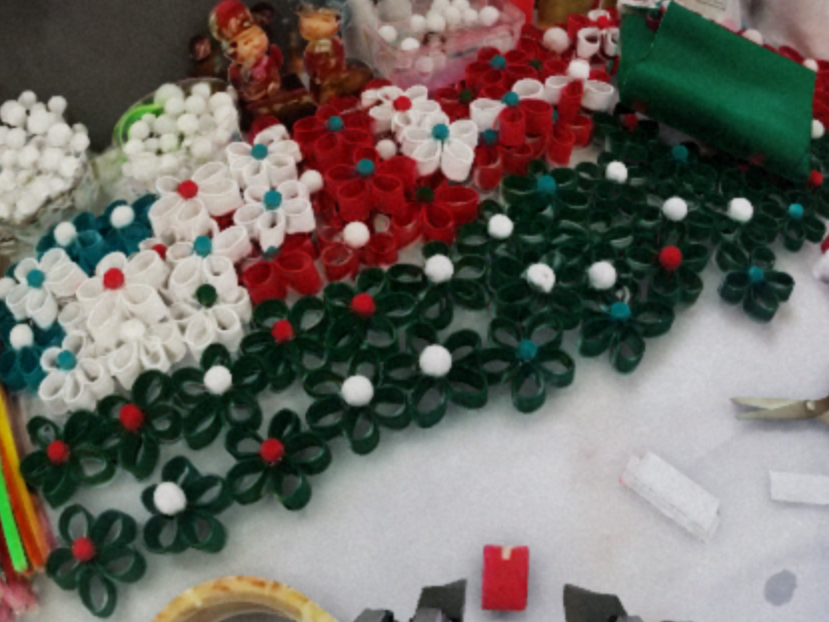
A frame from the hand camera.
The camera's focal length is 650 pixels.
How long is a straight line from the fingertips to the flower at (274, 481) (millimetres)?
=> Around 108 mm, I'd say.
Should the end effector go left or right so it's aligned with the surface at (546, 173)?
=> The answer is right.
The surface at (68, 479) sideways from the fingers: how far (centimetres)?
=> Should be 19.9 cm to the left.
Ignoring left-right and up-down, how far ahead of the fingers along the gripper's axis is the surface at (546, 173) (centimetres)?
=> Approx. 12.3 cm.
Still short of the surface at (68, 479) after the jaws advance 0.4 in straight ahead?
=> Yes
